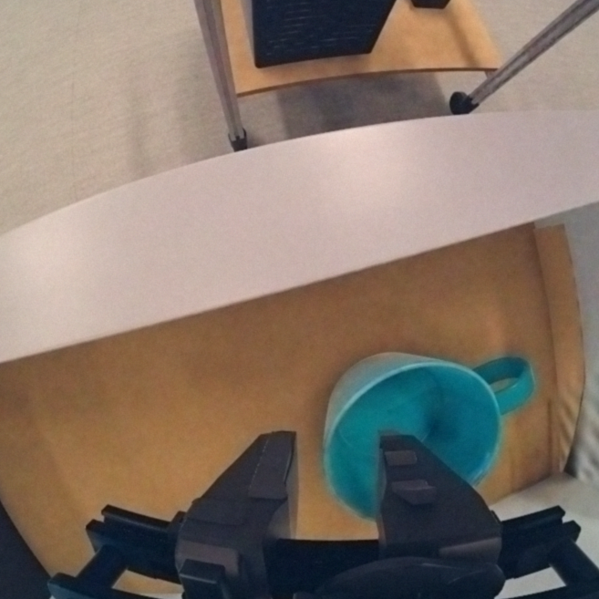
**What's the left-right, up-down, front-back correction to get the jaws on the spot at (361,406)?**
right 1.0 cm, up 0.5 cm, forward 4.0 cm

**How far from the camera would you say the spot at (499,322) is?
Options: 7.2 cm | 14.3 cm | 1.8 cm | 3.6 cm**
14.3 cm

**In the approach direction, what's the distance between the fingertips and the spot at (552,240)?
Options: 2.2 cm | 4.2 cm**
4.2 cm

